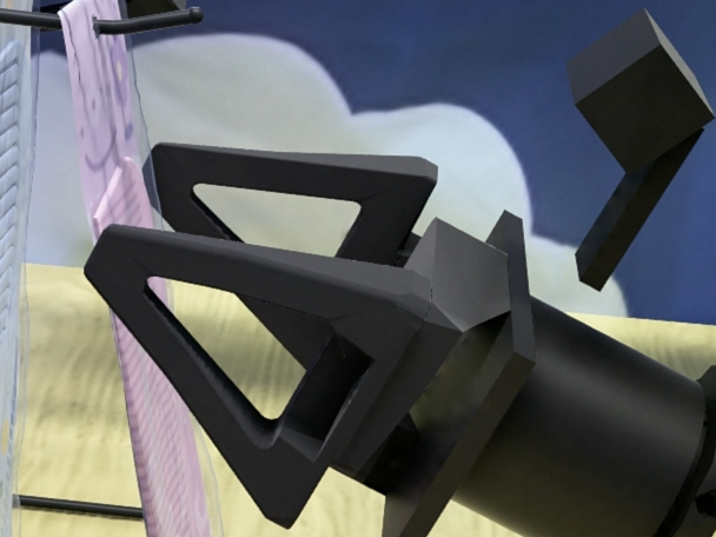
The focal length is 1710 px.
Q1. Depth estimate for the blue comb at (1, 309), please. Give it in inches. Tell me briefly.
A1. 22.2in from the camera.

Q2. Where along the depth axis is the surface at (220, 230), counting from the camera (inches)? Tell me briefly.
A2. 18.6in or so.

Q3. Is it the surface at (185, 147) or the surface at (219, 264) that's farther from the camera? Tell me briefly.
A3. The surface at (185, 147) is farther.

Q4. depth of the surface at (289, 428)
Give it in inches. Tell me briefly.
A4. Somewhere near 16.1in.

Q5. distance from camera to the surface at (648, 393) (inches)? Tell me briefly.
A5. The depth is 17.1in.

Q6. Tell me how far it is between the surface at (289, 428) and the surface at (376, 279). Give it in inches. Tell me briefly.
A6. Best guess: 1.7in.

